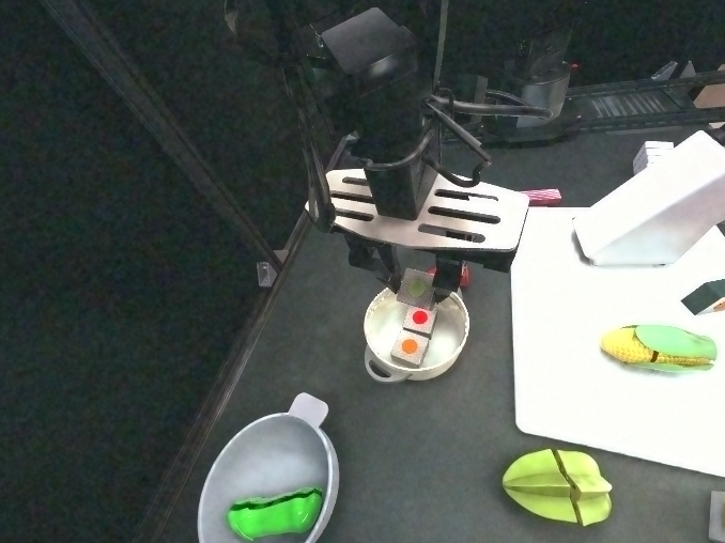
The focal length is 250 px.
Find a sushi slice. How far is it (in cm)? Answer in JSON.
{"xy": [413, 293], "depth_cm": 25.9}
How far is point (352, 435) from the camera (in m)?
0.280
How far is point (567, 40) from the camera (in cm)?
46.9
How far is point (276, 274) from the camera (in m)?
0.410
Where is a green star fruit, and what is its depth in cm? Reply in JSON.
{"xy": [592, 484], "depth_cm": 19.3}
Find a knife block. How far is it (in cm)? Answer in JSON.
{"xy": [650, 205], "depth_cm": 27.8}
